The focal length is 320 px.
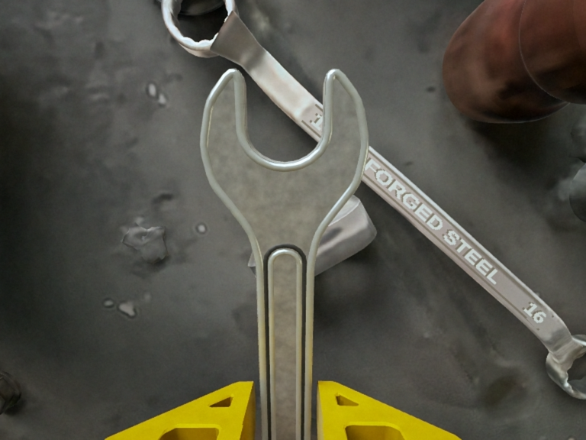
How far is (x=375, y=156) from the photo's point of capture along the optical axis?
13.3cm

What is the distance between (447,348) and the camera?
171mm

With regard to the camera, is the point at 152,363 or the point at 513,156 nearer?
the point at 513,156

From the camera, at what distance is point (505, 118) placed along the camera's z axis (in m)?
0.125

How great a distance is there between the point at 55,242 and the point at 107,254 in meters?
0.025

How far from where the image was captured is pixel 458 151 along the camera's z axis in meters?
0.149

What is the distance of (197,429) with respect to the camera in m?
0.064

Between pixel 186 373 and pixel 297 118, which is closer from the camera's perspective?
pixel 297 118

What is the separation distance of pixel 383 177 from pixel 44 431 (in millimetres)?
224

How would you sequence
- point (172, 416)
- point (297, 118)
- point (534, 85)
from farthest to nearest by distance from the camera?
point (297, 118), point (534, 85), point (172, 416)

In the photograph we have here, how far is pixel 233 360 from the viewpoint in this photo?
6.73 inches

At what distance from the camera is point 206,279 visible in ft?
0.527

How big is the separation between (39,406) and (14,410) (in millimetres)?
14

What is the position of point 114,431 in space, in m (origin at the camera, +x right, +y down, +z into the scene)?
(-0.099, 0.117, 0.180)

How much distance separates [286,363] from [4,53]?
0.558ft

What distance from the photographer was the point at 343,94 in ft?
0.209

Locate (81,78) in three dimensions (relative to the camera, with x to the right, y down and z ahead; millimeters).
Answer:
(-91, -61, 140)
